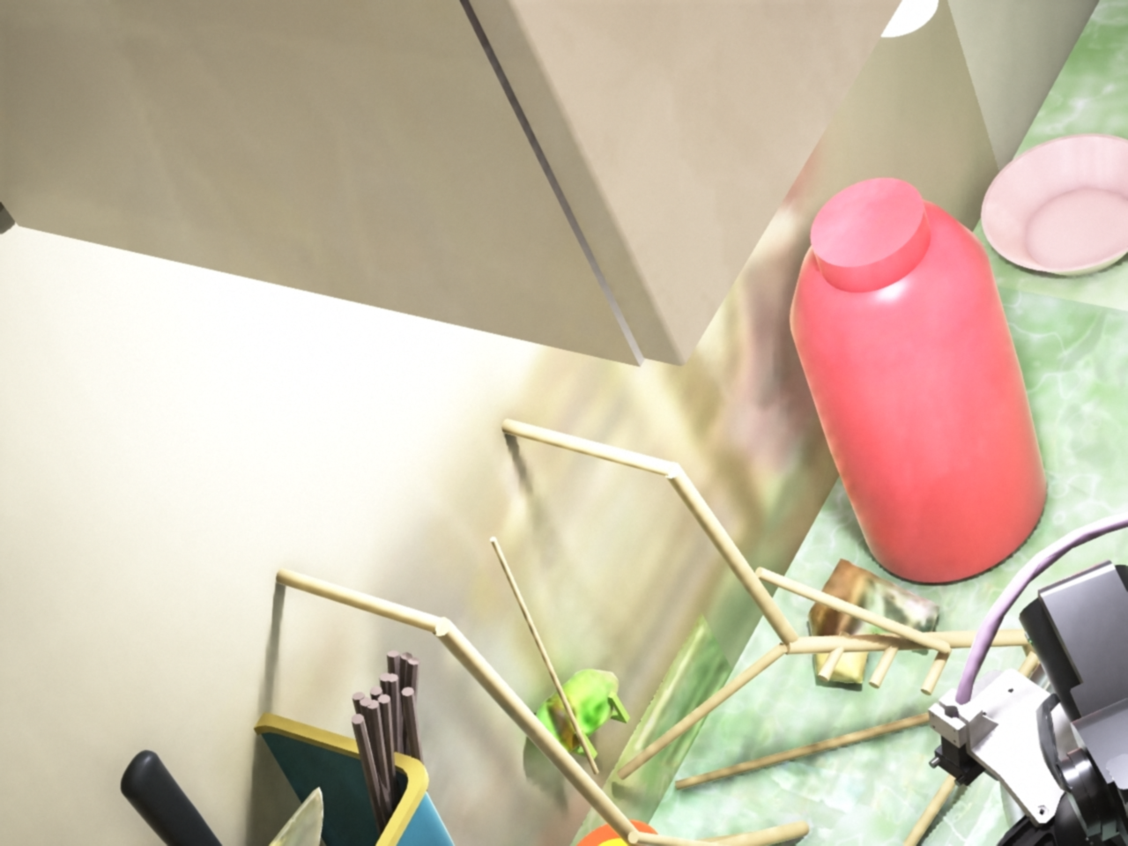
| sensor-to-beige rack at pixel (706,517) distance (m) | 1.36 |
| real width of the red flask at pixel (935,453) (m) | 0.13 |
